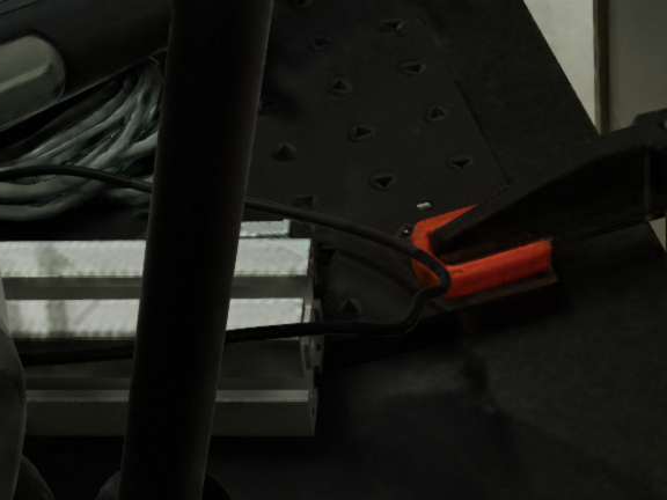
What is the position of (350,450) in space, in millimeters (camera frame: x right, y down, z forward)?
(5, 57, 632)

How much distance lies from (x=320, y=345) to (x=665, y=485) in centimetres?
10.5

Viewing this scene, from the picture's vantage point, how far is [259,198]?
695 millimetres

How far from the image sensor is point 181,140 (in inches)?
12.60

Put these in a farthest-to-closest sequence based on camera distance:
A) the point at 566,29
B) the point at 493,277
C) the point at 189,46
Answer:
the point at 566,29 > the point at 493,277 > the point at 189,46

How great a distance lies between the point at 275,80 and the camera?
738 mm

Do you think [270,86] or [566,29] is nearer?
[270,86]

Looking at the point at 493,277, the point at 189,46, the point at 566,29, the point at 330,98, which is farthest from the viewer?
the point at 566,29

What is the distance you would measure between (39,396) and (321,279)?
95 millimetres

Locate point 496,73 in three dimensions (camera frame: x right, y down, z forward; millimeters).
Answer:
(55, -59, 749)

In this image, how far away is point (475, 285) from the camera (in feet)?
2.15

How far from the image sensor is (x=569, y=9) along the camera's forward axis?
1.93 metres

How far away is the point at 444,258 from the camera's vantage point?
65.4cm

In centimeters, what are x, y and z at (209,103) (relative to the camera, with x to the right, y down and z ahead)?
(-1.8, -2.1, 31.5)

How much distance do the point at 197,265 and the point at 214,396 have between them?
0.105ft

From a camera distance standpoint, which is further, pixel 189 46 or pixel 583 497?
pixel 583 497

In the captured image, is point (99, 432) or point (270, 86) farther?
point (270, 86)

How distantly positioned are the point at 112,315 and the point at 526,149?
0.17 meters

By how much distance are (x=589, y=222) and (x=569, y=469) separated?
0.08m

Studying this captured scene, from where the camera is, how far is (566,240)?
2.162ft

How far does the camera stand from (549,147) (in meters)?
0.72

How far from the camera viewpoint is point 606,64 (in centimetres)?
151.7

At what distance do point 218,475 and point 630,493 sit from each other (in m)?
0.12
